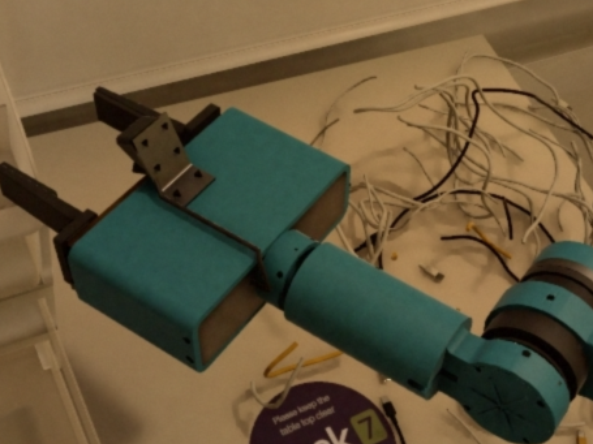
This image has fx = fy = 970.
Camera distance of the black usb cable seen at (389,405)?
804 mm
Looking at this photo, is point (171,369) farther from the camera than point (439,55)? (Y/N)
N
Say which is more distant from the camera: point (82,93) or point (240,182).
point (82,93)
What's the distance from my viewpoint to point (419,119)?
997 mm
